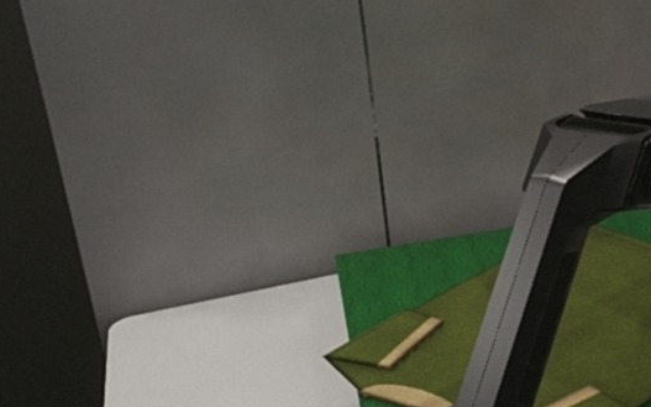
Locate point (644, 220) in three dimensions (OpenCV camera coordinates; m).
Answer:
(0.397, 0.021, 1.305)

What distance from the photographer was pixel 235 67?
1325mm

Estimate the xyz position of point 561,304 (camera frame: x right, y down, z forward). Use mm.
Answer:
(172, 74, 770)

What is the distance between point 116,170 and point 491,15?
521mm

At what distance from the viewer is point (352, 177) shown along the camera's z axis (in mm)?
1408

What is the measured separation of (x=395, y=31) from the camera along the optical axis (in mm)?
1340

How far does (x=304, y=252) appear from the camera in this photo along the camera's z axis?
1.440 metres

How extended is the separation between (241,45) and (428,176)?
1.026 ft

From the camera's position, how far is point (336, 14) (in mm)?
1319

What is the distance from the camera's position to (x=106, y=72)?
130.3cm

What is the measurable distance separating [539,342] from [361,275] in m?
0.536

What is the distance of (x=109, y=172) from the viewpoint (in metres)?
1.353

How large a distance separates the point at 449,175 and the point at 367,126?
5.39 inches

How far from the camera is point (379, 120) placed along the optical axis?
1383 millimetres

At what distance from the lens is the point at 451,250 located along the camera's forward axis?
4.285ft

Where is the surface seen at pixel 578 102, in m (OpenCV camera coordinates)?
(0.344, -0.138, 1.420)
